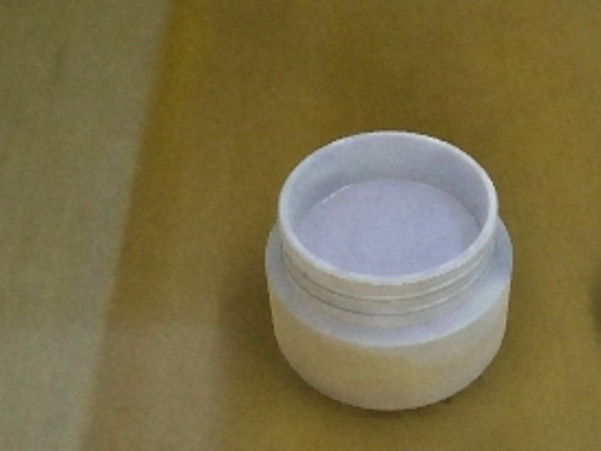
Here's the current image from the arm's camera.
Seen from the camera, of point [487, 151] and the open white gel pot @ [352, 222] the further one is point [487, 151].
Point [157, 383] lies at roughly 0.142 m from the camera.
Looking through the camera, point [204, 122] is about 0.183 m away.
